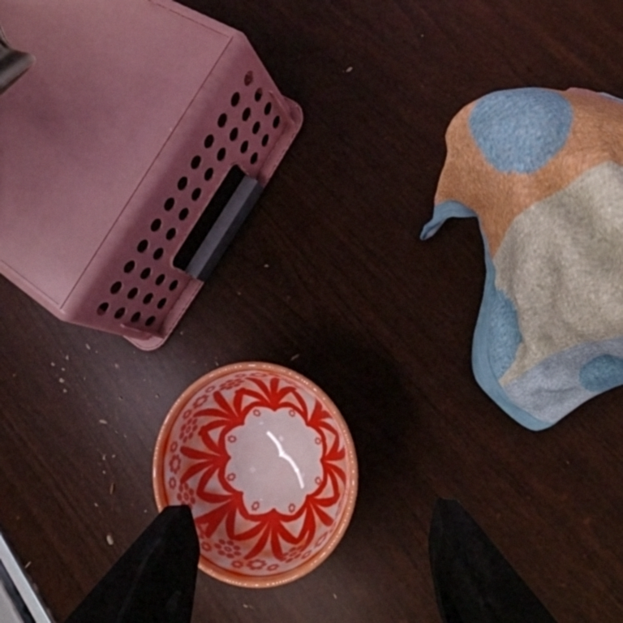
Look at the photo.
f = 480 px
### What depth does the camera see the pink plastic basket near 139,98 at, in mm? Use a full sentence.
The camera is separated from the pink plastic basket near 139,98 by 275 mm.

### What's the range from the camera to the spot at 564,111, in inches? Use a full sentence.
The range from the camera to the spot at 564,111 is 8.4 in.

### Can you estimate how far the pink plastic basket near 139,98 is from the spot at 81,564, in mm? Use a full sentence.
Measured in 3D, the distance from the spot at 81,564 to the pink plastic basket near 139,98 is 309 mm.

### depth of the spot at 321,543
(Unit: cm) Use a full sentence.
From the lens, the spot at 321,543 is about 24.7 cm away.

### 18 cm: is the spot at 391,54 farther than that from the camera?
Yes

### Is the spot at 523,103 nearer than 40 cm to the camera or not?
Yes

